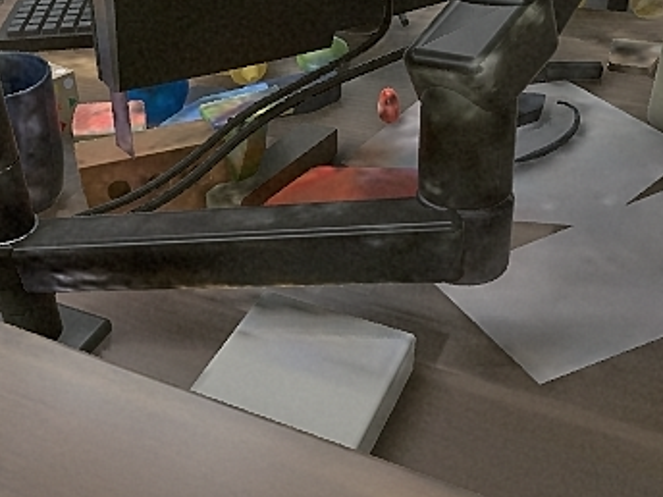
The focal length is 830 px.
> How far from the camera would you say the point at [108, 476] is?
331 millimeters.
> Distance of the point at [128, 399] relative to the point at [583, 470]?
248 millimeters.
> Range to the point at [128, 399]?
366 millimeters.
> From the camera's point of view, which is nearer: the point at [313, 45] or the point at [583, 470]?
The point at [583, 470].
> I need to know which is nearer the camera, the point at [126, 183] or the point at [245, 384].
The point at [245, 384].
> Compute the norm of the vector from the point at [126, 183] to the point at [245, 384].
242 millimeters.
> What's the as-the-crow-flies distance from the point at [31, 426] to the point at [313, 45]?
344 millimeters.
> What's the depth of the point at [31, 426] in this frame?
352 millimeters.
